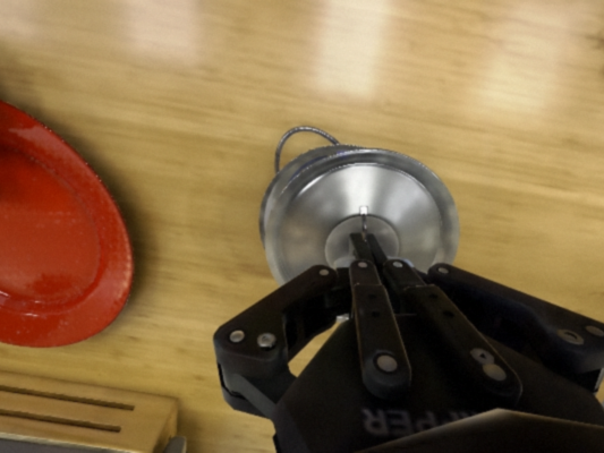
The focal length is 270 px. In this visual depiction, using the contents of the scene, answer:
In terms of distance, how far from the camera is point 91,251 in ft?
0.93

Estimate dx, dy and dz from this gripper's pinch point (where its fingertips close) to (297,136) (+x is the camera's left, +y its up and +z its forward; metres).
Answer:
(0.041, 0.092, 0.069)

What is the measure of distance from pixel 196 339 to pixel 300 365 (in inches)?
5.02

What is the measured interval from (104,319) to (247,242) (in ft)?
0.56

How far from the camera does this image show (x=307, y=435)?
6.0 cm

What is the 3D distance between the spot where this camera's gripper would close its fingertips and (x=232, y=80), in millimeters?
171

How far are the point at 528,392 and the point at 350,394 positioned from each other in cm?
4.4

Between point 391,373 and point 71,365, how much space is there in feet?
1.43

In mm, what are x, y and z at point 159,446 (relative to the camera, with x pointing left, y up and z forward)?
(164, -254, 320)

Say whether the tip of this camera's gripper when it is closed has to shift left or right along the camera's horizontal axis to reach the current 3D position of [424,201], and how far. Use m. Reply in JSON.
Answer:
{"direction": "right", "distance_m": 0.036}

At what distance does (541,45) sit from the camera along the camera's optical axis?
0.21 m

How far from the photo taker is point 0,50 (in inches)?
8.84

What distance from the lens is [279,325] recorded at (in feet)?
0.30

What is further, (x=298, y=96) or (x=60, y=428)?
(x=60, y=428)

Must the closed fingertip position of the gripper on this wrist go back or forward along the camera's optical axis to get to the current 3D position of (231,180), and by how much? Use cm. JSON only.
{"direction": "forward", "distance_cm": 8.5}

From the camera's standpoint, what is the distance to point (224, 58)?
0.724ft

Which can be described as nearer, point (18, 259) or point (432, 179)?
point (432, 179)

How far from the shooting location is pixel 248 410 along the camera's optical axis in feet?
0.29

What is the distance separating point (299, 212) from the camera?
6.62 inches

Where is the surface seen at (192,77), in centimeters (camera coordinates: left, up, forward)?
(9.0, 12.2, 22.6)

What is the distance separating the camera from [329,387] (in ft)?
0.23

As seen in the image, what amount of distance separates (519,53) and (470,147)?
75 mm

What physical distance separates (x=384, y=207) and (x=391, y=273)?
0.05 metres

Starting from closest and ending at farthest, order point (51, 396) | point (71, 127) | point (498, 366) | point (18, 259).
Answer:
point (498, 366)
point (71, 127)
point (18, 259)
point (51, 396)

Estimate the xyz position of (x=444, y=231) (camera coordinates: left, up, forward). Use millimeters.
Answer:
(-90, -3, 171)

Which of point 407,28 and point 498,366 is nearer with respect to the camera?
point 498,366

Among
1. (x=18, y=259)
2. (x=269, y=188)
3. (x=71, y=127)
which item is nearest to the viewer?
(x=269, y=188)
